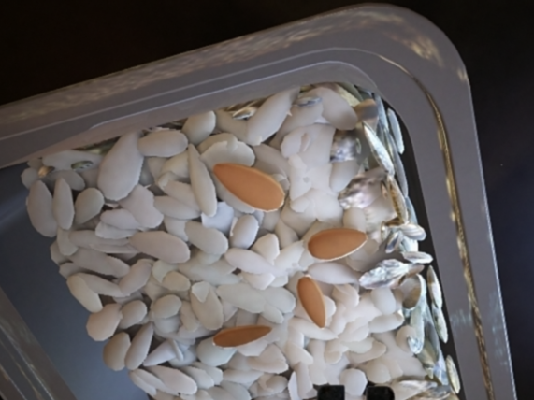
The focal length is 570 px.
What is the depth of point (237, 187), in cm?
13.7
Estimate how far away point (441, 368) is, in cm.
19.7
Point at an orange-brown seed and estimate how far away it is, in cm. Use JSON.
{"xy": [237, 178], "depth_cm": 13.6}
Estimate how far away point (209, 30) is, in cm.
16.9
